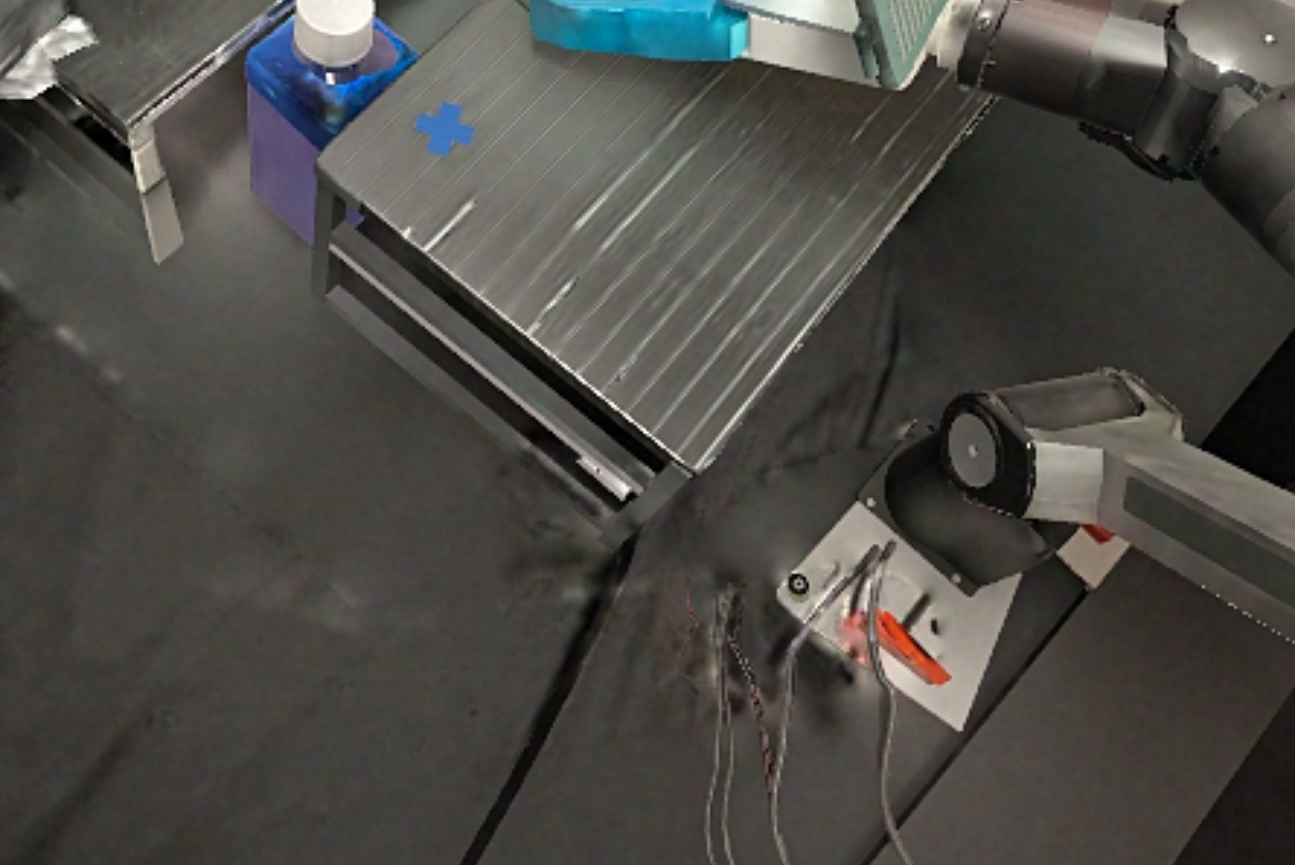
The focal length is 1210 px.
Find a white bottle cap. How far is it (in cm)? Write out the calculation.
Pixel: (344, 36)
Opposite edges: (294, 18), (371, 18)
Size in the image = 371 - 294 = 77 px
True size ≈ 3.8 cm
Depth = focal length × true size / size in the image = 1210 × 3.8 / 77 = 59.7 cm
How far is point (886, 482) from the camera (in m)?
0.768
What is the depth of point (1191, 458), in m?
0.578
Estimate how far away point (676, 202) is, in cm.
63.6
